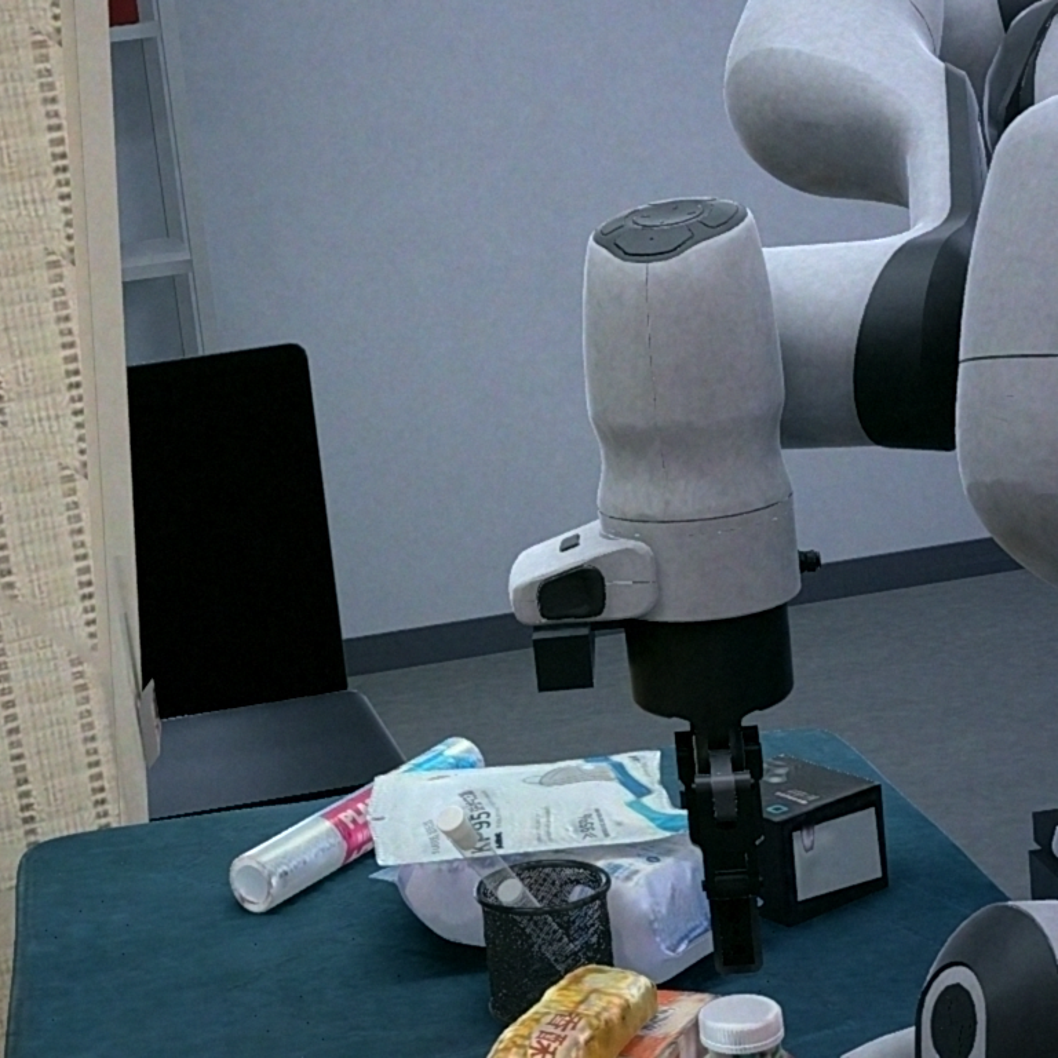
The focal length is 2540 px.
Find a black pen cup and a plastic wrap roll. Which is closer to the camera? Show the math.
Black pen cup: at (510, 992), depth ≈ 164.7 cm
Plastic wrap roll: at (251, 871), depth ≈ 193.0 cm
Comparison: 164.7 < 193.0
Answer: black pen cup
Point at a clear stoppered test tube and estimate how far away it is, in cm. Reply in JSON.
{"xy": [478, 846], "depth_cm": 158.9}
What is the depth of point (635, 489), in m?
1.122
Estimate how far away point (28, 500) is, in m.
2.150
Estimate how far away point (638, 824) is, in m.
1.718
